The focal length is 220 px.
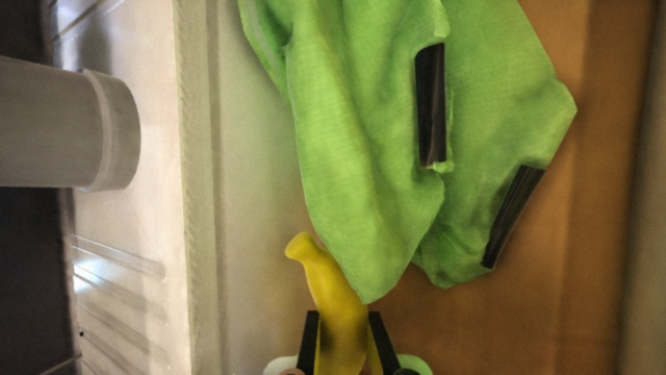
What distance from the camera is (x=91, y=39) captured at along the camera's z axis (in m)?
0.099

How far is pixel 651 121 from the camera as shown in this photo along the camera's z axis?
0.077m

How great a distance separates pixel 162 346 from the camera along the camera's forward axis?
0.290ft

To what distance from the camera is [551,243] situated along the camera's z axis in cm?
9.4

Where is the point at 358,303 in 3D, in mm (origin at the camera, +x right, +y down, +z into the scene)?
(12, 56, 105)

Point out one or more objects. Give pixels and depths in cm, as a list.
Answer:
- green cloth (440, 100): 9.0 cm

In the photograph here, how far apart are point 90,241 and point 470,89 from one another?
211 millimetres

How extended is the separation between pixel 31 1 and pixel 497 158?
0.249 metres

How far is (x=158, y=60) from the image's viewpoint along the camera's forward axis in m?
0.076

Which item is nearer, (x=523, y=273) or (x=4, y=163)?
(x=4, y=163)

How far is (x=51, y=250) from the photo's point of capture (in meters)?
0.123

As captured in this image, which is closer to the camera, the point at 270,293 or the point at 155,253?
the point at 155,253

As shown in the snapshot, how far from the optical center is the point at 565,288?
0.094 m

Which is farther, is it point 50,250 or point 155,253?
point 50,250

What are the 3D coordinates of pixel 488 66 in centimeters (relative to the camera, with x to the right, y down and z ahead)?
(7.1, -5.5, 9.8)

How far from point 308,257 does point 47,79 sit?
10.9cm

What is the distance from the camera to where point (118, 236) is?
0.100 m

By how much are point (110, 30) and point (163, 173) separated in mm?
68
